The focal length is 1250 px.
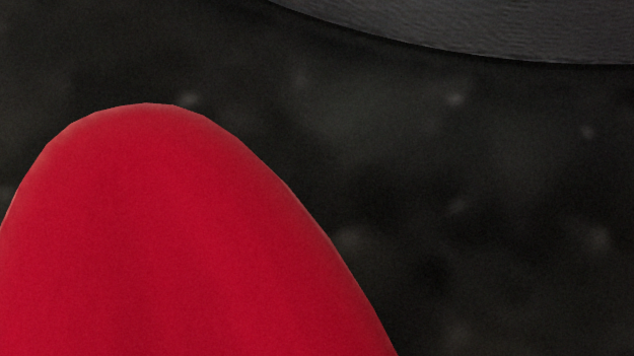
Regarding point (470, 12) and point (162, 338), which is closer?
point (162, 338)

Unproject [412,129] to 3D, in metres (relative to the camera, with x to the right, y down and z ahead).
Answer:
(0.016, -0.008, 0.218)

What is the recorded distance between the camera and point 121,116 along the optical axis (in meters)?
0.112

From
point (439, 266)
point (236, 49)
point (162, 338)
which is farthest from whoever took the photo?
point (236, 49)

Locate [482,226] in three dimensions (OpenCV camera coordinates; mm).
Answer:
(27, 8, 208)

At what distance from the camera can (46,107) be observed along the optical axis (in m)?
0.219

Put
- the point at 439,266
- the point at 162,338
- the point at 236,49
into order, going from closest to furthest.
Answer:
the point at 162,338 → the point at 439,266 → the point at 236,49

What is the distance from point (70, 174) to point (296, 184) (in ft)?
0.354

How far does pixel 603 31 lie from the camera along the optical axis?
0.678 ft

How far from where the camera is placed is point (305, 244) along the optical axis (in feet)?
0.335

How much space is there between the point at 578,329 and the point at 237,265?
113mm

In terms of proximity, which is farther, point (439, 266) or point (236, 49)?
point (236, 49)

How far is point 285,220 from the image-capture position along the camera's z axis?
0.339 feet

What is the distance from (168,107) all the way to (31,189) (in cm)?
1.5

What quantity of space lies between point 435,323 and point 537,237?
0.92 inches

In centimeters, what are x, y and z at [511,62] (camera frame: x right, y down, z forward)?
(3.5, -2.1, 22.7)

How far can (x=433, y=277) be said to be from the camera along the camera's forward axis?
0.203 meters

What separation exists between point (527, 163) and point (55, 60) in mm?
86

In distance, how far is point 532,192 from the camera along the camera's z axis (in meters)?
0.212

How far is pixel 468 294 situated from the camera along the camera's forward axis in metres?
0.202

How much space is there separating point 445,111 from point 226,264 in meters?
0.127

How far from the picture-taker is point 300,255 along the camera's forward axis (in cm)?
10.0
